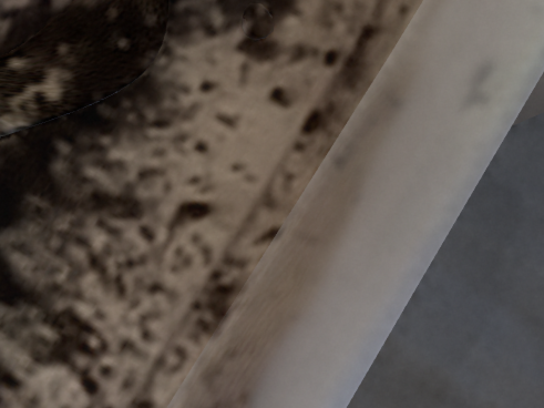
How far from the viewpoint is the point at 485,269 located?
2.264 feet

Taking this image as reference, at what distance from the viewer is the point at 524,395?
0.675m

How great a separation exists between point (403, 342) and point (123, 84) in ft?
1.145

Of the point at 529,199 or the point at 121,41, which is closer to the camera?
the point at 121,41

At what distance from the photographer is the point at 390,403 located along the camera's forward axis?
66.8 centimetres

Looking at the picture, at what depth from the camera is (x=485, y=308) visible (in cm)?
68.5

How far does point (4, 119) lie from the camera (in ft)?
1.122

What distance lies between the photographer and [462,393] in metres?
0.673

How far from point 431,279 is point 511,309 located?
3.5cm

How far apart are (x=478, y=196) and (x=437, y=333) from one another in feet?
0.205

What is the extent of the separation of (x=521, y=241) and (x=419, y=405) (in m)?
0.084

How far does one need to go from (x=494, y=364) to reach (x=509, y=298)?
29mm

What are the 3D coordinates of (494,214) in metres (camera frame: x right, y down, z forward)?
(0.094, 0.004, 0.698)

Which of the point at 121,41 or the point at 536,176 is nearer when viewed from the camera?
the point at 121,41

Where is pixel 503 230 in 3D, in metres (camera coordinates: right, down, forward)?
(0.097, 0.011, 0.697)

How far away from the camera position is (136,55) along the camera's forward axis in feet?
1.148

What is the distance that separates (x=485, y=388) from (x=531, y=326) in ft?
0.109

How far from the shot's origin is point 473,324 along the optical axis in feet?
2.239

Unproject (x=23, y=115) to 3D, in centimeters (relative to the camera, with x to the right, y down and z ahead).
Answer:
(-5.1, -1.8, 34.3)

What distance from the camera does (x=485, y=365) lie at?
67.8 centimetres
